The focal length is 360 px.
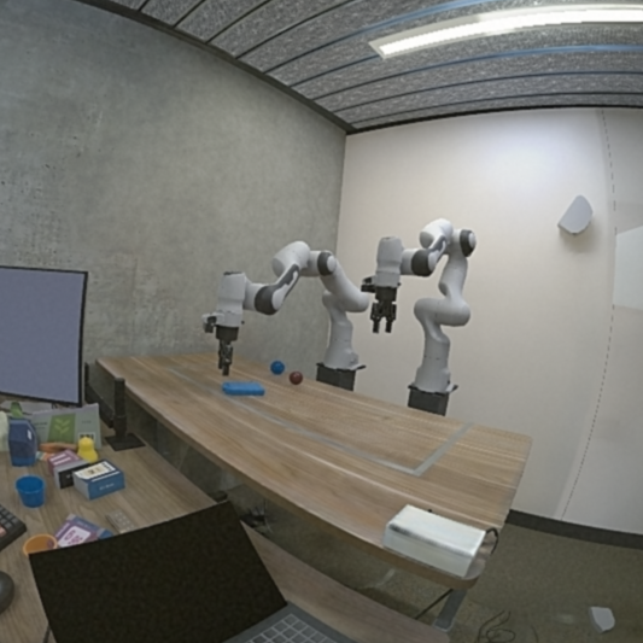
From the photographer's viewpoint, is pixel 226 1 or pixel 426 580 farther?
pixel 426 580

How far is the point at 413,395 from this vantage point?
1.455 metres

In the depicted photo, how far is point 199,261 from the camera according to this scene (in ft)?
5.379

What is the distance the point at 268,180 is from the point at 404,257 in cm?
108.0

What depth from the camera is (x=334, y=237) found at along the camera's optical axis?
8.032 feet

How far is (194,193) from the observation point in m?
1.556

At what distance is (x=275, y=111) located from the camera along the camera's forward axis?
1850mm

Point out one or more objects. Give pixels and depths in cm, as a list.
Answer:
- grey-green box (63, 422): 76.0 cm
- blue white box (98, 472): 65.2 cm
- dark blue container (19, 442): 60.5 cm

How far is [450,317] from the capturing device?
4.494ft

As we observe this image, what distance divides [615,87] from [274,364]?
89.16 inches

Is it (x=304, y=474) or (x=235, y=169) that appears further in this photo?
(x=235, y=169)

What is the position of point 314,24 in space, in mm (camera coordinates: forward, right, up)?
(1209, -13, 1336)

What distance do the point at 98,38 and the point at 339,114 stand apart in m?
1.609

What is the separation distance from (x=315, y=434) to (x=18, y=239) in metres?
1.263

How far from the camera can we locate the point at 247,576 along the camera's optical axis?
16.71 inches

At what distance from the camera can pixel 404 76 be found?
5.184 feet

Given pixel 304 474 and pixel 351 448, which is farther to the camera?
pixel 351 448

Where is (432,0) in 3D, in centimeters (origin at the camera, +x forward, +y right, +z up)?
(95.8, 47.2, 126.8)
